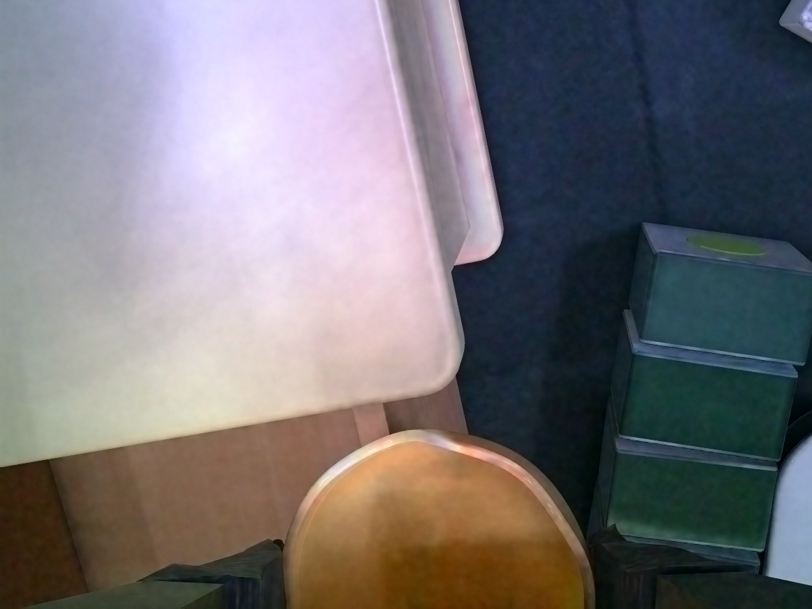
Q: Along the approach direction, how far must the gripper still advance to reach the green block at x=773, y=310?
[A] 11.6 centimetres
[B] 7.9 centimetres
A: [B]
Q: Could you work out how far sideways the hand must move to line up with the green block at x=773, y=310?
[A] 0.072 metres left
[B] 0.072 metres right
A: [B]
